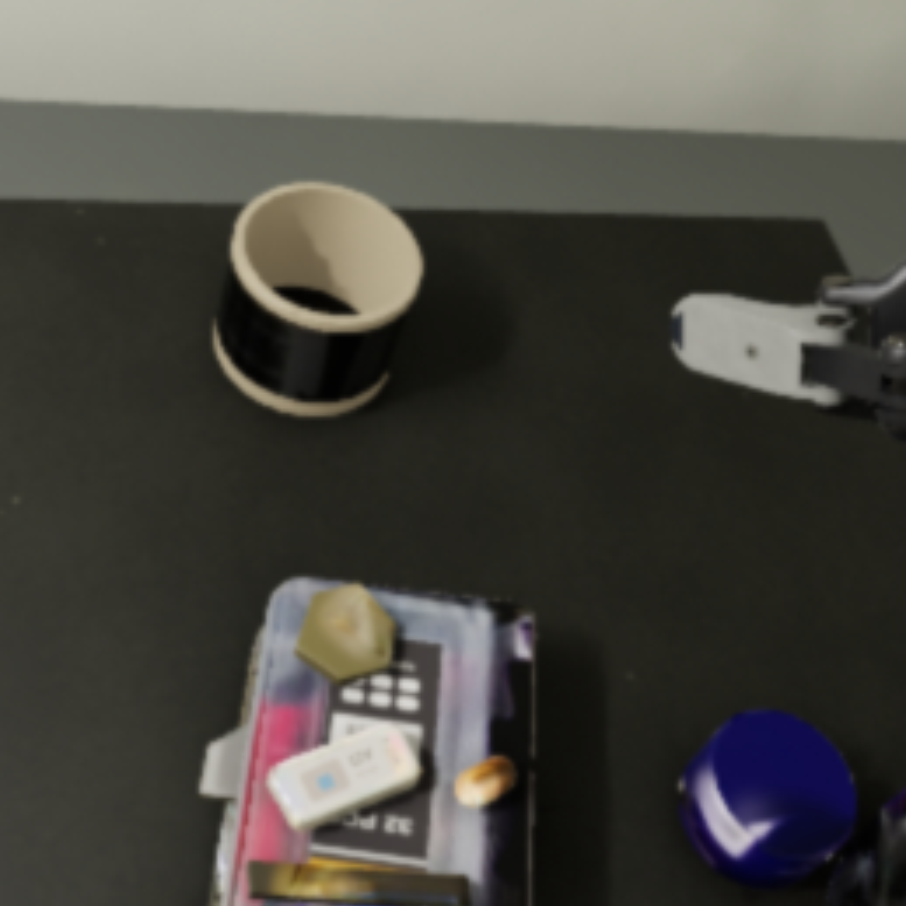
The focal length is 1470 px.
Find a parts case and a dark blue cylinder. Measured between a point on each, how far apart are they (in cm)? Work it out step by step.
Parts case: pixel (480, 687), depth ≈ 59.3 cm
Dark blue cylinder: pixel (743, 820), depth ≈ 60.3 cm
Gap in the image plane ≈ 12.2 cm
Depth gap = 60.3 − 59.3 = 1.0 cm
Distance = √(gap in the image plane² + depth gap²) = √(12.2² + 1.0²) = 12.2 cm
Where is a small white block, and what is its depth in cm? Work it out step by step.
Position in the image: (390, 767)
Opposite edges: (276, 803), (412, 749)
Span in pixels = √((412 − 276)² + (803 − 749)²) = 146 px
Physical span ≈ 5.5 cm
Distance = focal length × physical span / span in pixels = 1470 × 5.5 / 146 = 55.4 cm
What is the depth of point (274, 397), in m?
0.707
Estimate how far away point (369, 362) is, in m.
0.698
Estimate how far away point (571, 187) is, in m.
2.113
